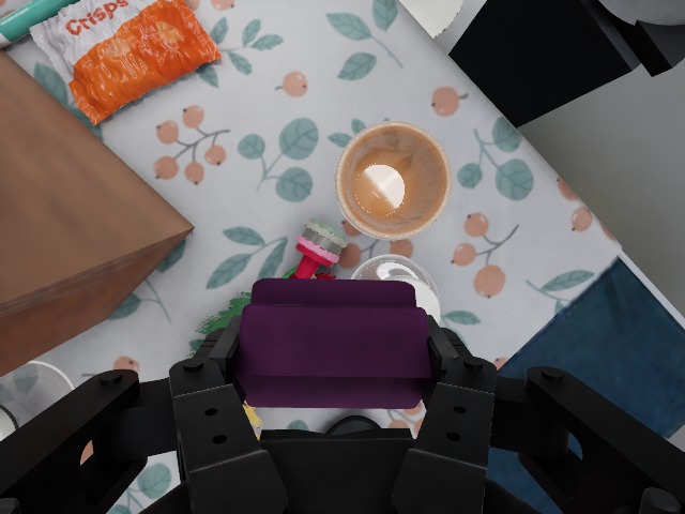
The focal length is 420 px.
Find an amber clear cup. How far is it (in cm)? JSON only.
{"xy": [383, 170], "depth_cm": 33.9}
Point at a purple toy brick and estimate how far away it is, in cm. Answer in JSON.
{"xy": [300, 327], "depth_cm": 13.0}
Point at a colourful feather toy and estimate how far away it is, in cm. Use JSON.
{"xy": [320, 247], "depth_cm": 32.2}
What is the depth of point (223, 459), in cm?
6.8
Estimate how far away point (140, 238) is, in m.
0.271
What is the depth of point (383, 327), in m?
0.131
